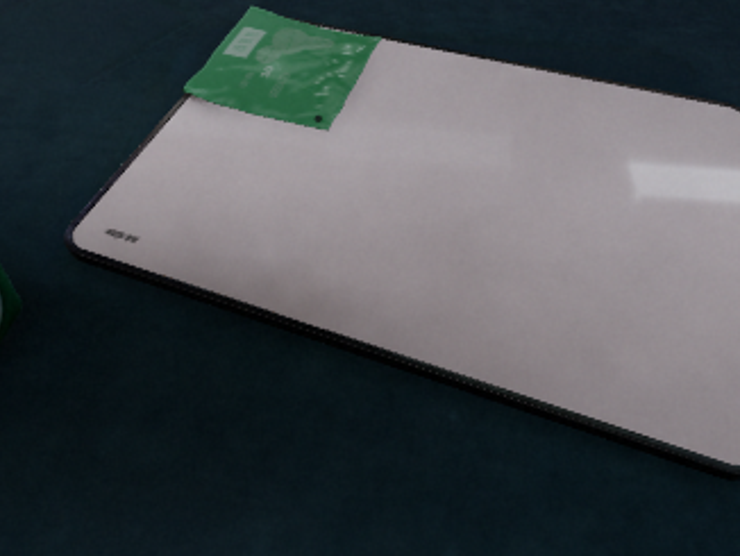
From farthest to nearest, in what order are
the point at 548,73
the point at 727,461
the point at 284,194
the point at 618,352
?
the point at 548,73 → the point at 284,194 → the point at 618,352 → the point at 727,461

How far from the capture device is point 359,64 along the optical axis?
0.35 m

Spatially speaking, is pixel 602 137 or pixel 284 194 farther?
pixel 602 137

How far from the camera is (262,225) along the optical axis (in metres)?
0.27

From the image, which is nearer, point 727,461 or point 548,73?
point 727,461

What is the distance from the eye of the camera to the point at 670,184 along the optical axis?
30.4 centimetres

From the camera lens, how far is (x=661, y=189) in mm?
301

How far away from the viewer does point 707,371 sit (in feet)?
0.77

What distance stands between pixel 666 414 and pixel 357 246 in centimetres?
13.7

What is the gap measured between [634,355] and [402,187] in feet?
0.41

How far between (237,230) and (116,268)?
0.184 ft

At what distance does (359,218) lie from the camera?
27.4cm

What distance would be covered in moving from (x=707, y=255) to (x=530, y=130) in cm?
10.6

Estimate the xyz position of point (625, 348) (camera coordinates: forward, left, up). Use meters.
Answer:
(0.238, -0.098, -0.029)

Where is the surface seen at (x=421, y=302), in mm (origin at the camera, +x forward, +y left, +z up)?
(245, -20, -12)

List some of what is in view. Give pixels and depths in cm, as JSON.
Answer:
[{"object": "white board", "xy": [616, 200], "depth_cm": 29.4}, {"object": "green packet", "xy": [248, 73], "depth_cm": 33.3}]

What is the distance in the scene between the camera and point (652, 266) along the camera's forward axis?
26.8 centimetres

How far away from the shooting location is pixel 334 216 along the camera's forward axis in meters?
0.27
